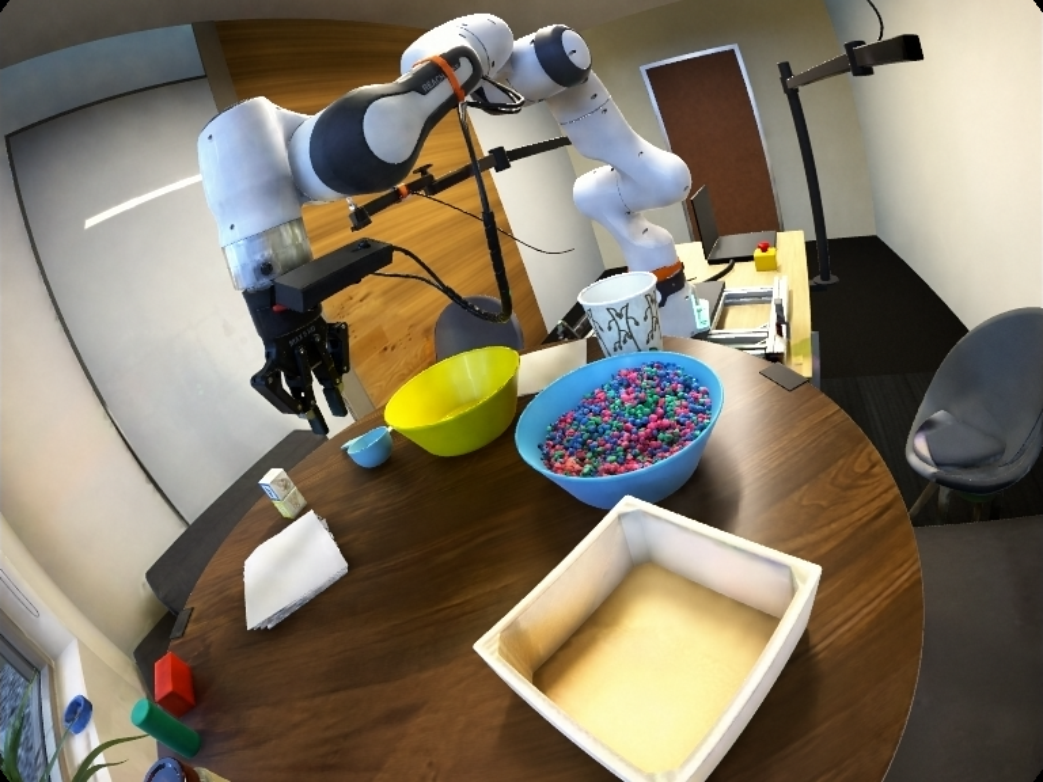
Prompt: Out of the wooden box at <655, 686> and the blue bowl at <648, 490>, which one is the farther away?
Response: blue bowl

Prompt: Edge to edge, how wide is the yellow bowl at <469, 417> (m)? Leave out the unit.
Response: 0.141

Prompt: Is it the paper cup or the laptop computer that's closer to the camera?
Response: paper cup

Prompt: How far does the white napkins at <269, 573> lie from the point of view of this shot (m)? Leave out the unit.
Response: 0.391

